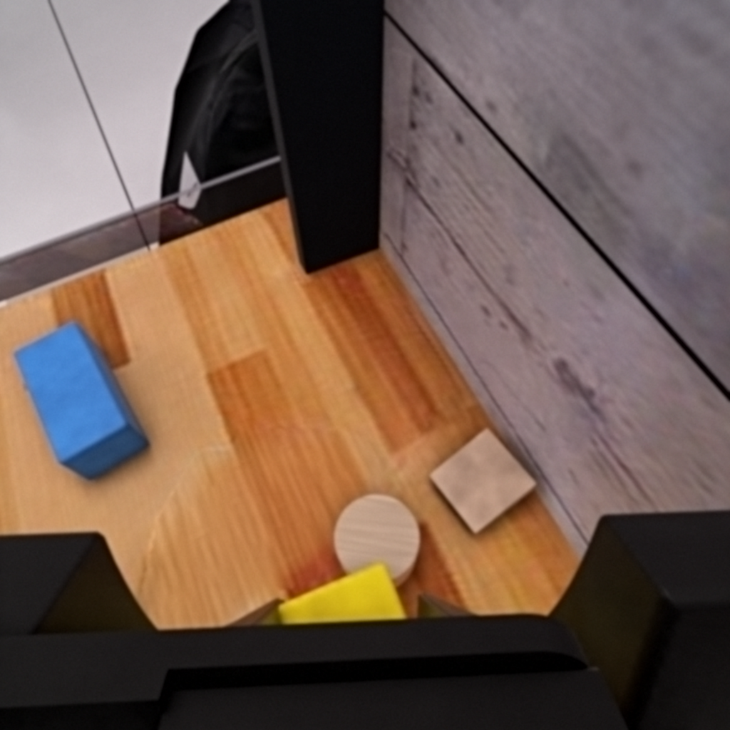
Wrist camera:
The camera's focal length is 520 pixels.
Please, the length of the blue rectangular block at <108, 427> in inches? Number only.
2.7

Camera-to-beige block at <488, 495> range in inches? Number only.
8.2

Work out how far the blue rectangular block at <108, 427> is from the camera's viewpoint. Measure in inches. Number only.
8.4

